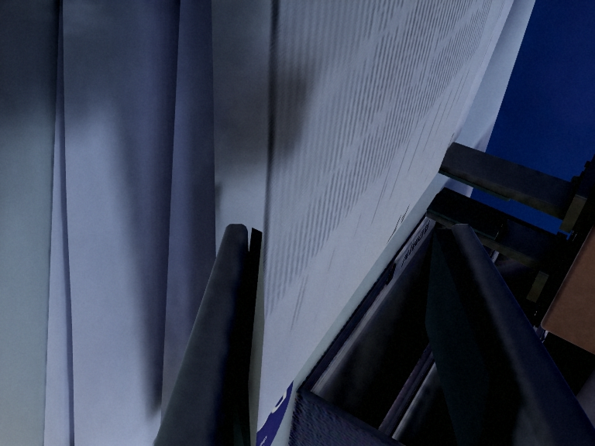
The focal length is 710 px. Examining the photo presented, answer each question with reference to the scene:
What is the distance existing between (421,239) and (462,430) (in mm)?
540

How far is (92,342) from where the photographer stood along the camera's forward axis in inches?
8.27

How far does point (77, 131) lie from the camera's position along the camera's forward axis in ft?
0.54

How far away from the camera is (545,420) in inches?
3.29

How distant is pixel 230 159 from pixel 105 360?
113 mm

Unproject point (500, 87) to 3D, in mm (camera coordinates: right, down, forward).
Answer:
(199, -134, 694)

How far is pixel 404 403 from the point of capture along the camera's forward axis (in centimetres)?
50.0

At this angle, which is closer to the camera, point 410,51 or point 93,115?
point 93,115

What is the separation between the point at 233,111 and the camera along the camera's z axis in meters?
0.13

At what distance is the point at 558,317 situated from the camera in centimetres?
41.2

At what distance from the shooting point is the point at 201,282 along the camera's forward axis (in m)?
0.24

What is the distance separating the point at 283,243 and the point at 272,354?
0.06 meters

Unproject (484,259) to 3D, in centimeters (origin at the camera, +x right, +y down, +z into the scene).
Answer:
(3.1, 0.6, 11.7)

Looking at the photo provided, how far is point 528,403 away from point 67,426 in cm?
17.8

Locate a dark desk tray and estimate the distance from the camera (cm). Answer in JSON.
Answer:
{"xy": [364, 348], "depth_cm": 62.0}

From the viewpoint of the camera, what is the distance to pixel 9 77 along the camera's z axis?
5.73 inches

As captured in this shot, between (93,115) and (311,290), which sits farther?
(311,290)

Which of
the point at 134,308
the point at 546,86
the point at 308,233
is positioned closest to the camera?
the point at 308,233
